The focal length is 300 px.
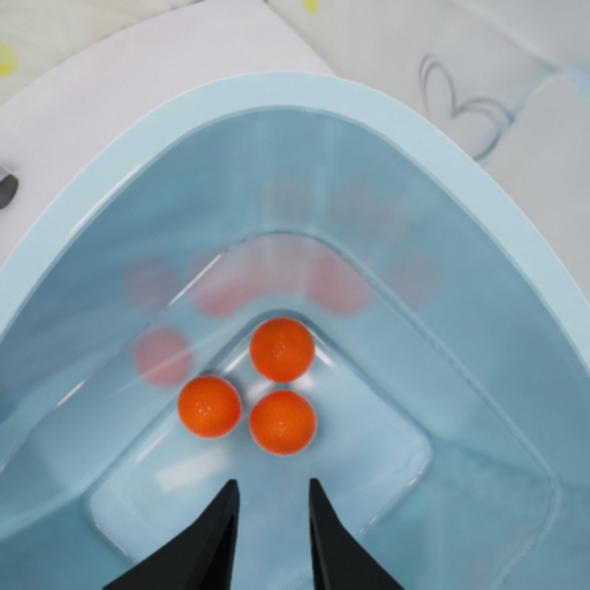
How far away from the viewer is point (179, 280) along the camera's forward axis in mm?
90

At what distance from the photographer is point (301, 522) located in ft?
0.636

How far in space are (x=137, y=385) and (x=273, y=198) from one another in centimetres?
10.2

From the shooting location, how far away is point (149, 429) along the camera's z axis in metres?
0.201

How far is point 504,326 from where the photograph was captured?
6.2 centimetres

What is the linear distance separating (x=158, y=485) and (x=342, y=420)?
0.157m

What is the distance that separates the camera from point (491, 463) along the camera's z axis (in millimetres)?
136

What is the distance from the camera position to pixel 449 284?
0.225 feet

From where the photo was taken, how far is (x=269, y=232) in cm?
10.2

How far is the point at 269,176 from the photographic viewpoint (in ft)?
0.237

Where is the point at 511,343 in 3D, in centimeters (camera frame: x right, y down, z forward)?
(5.5, 1.3, 6.4)

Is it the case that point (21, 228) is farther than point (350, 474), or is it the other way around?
point (21, 228)

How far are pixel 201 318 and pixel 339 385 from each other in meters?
0.127

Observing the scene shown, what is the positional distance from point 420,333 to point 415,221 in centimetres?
5.0

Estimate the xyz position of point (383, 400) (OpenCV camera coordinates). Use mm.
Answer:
(67, 80, 215)

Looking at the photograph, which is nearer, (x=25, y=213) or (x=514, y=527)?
(x=514, y=527)
